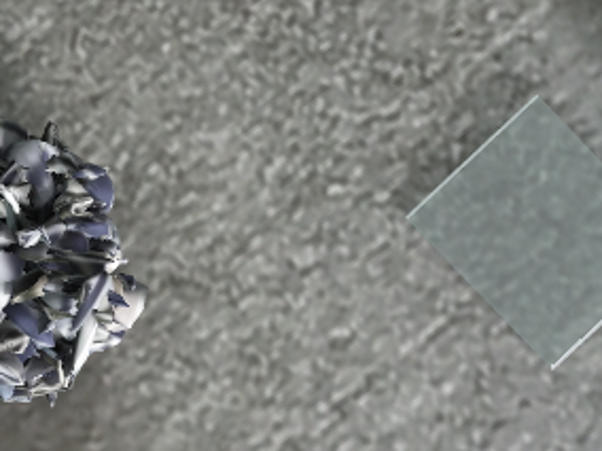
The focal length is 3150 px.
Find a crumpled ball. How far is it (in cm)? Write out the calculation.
Location: (20, 255)
Edge pixels: (51, 122), (51, 406)
Size in the image = 406 − 122 = 284 px
True size ≈ 8.7 cm
Distance from the camera = focal length × true size / size in the image = 3150 × 8.7 / 284 = 96.5 cm
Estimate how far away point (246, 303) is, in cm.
99.8
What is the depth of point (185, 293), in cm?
99.8
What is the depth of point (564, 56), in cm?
101.5
